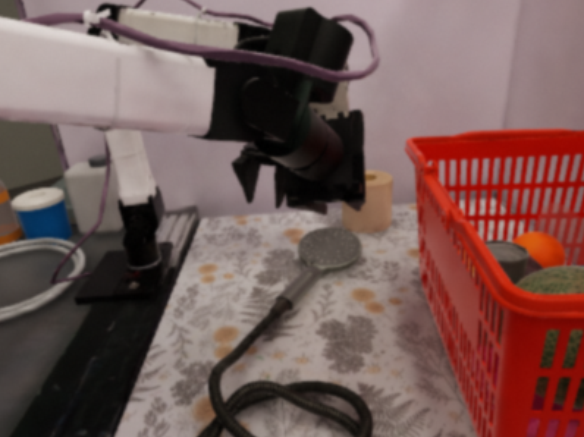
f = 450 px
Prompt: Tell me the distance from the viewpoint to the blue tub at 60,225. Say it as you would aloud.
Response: One thousand thirty-six millimetres.

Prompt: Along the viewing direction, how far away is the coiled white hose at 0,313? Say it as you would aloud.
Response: Seven hundred sixty-seven millimetres.

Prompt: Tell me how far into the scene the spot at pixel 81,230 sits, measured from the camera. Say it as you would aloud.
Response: One thousand sixty-two millimetres.

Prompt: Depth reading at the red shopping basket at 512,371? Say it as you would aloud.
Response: Three hundred seventy-one millimetres.

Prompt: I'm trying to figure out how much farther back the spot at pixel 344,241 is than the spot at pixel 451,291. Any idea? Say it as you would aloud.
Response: Three hundred thirty-four millimetres.

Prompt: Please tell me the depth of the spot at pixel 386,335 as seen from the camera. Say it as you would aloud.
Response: Six hundred seventy-one millimetres.

